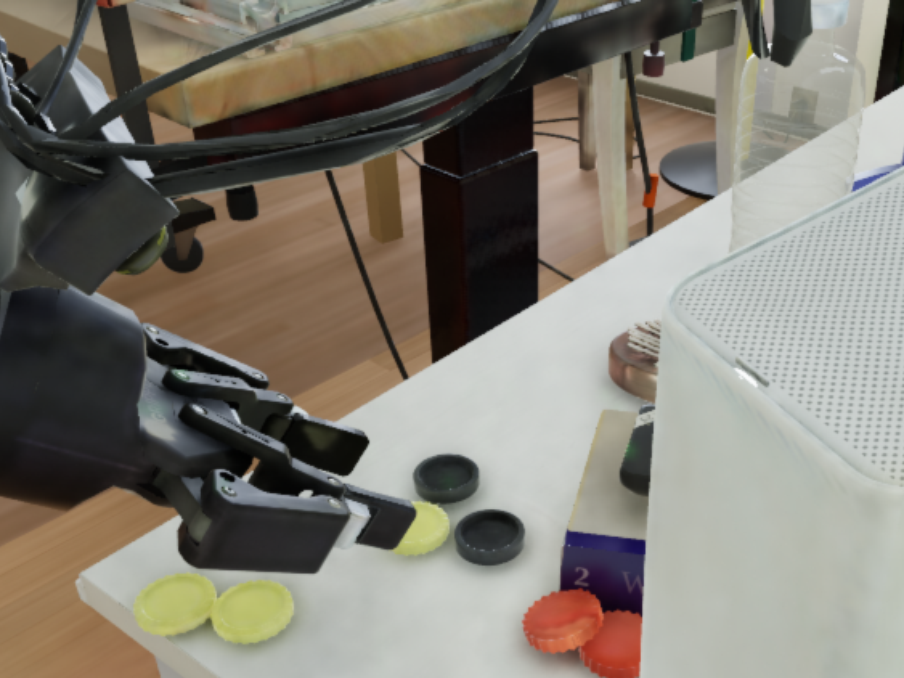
For a two-finger grasp, how wide is the red chip seen at (578, 611), in inches? -> 1.3 in.
I'm curious how wide the yellow disc seen at (260, 604) is. Answer in inches. -> 1.3 in.
Find the distance between the red chip seen at (578, 611) and the yellow disc seen at (260, 604). Answer in inches. -> 5.2 in.
